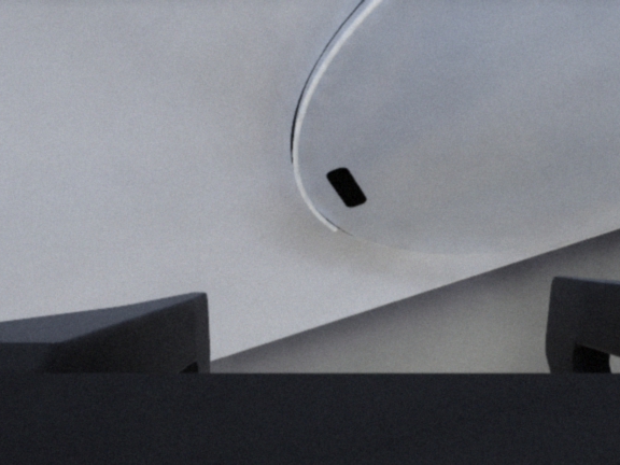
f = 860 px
1. Guess how far the surface at (156,324) is from the lens.
A) 10.5 centimeters
B) 16.3 centimeters
A
2. Checking: how far is the surface at (83,108) from my camera right now?
A) 13.2 centimeters
B) 9.0 centimeters
A
3. Given the surface at (404,98) and the surface at (398,261), return the one closer to the camera.
A) the surface at (404,98)
B) the surface at (398,261)
A
4. What's the camera depth reading for the surface at (361,170)?
A) 30.3 centimeters
B) 15.8 centimeters
B
5. Using depth, how far is the surface at (83,108) from the surface at (398,261)?
A) 8.8 centimeters
B) 12.6 centimeters
A
6. In the actual world, the surface at (404,98) is how far from the surface at (156,324)?
A) 11.5 centimeters
B) 6.0 centimeters
B
7. Calculate the distance from the surface at (547,194) to the surface at (361,170).
A) 9.8 centimeters
B) 4.6 centimeters
C) 20.8 centimeters
B
8. What distance is the surface at (547,194) from the camera at?
A) 9.8 centimeters
B) 18.0 centimeters
C) 33.2 centimeters
B
